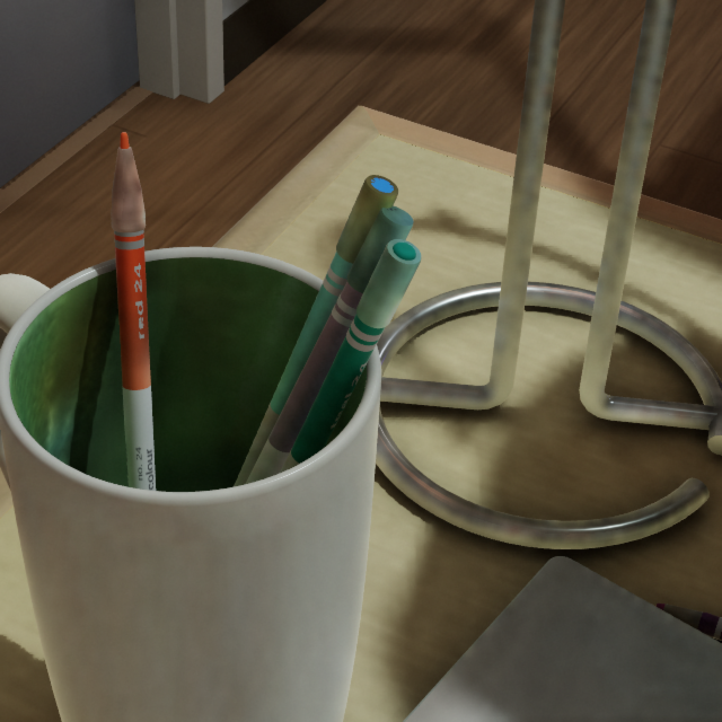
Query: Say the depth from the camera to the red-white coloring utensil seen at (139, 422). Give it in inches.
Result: The depth of the red-white coloring utensil seen at (139, 422) is 14.4 inches.
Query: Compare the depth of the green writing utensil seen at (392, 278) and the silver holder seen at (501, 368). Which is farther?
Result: Of the green writing utensil seen at (392, 278) and the silver holder seen at (501, 368), the one with the larger depth is the silver holder.
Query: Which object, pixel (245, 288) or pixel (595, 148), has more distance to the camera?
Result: Between pixel (245, 288) and pixel (595, 148), the one lying at greater depth is pixel (595, 148).
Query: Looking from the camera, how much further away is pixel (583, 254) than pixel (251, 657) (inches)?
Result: Seen from the camera, pixel (583, 254) lies further off than pixel (251, 657) by about 11.1 inches.
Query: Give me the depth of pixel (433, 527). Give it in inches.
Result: In this image, the depth of pixel (433, 527) is roughly 19.8 inches.
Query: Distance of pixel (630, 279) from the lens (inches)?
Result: The distance between the lens and pixel (630, 279) is 24.0 inches.
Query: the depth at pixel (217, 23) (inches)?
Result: The camera depth at pixel (217, 23) is 81.4 inches.
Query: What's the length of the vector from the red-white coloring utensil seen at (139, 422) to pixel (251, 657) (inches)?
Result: The red-white coloring utensil seen at (139, 422) and pixel (251, 657) sit about 2.6 inches from each other.
